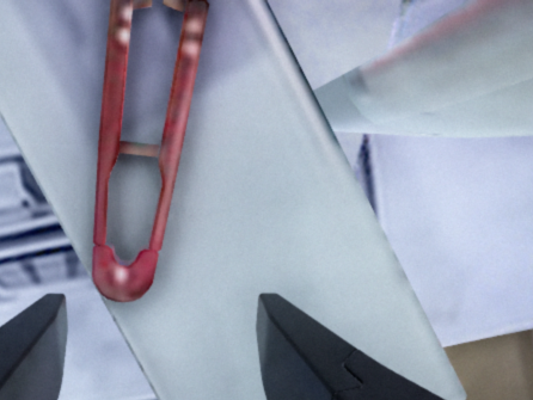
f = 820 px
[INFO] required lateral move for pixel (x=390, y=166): right
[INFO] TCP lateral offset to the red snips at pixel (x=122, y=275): left 0.009 m
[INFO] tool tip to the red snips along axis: 0.018 m
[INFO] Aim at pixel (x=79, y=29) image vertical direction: up
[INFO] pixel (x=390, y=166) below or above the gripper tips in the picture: above
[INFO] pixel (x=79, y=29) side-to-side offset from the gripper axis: left 0.020 m
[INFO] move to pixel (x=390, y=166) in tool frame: right 0.105 m, down 0.065 m and forward 0.187 m
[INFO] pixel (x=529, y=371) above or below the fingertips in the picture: below
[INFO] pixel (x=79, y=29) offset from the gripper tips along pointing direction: 0.055 m
